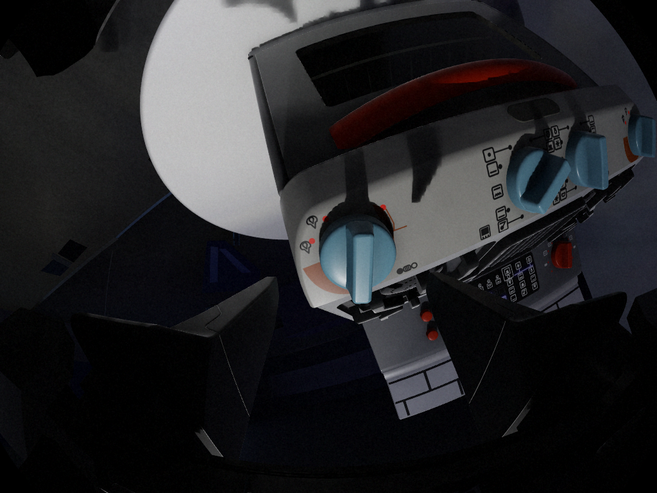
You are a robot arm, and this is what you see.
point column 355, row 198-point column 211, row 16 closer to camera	point column 355, row 198
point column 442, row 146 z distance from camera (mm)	127
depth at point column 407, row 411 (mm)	304
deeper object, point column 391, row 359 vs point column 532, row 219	point column 391, row 359
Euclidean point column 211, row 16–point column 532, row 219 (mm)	416
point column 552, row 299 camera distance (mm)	293
